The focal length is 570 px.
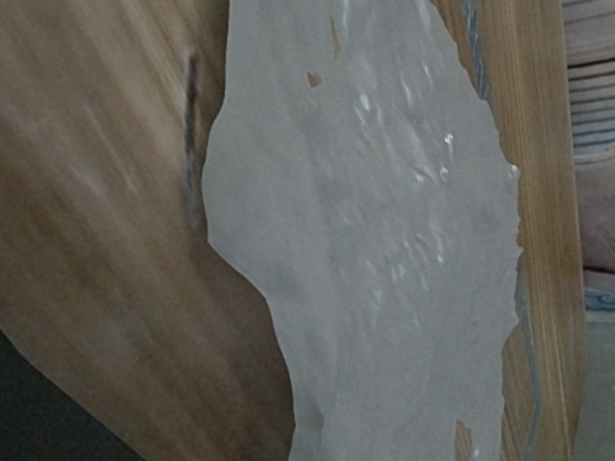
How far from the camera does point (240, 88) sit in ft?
0.428

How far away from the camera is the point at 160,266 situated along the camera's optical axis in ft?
0.419

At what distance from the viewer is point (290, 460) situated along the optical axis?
0.120m

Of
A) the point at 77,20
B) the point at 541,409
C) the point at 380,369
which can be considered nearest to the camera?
the point at 77,20

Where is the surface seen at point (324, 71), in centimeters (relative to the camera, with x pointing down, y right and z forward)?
(-4.8, 0.6, 17.8)

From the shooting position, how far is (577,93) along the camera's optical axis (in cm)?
56.0

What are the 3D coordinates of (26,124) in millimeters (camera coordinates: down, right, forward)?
(-17, -45, 105)

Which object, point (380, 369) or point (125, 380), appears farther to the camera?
point (380, 369)

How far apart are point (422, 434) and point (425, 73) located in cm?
14.8

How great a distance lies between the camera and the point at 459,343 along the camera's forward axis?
239 mm

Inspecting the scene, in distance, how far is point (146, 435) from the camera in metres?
0.125

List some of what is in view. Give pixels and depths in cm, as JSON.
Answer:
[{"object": "crumpled sheet", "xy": [314, 215], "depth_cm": 16.6}]

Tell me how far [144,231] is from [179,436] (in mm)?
46

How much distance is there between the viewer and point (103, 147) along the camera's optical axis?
117 millimetres

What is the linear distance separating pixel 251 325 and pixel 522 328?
30.5 centimetres

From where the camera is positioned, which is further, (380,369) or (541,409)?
(541,409)

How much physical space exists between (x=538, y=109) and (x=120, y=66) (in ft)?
1.239

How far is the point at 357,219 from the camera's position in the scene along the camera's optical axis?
0.186m
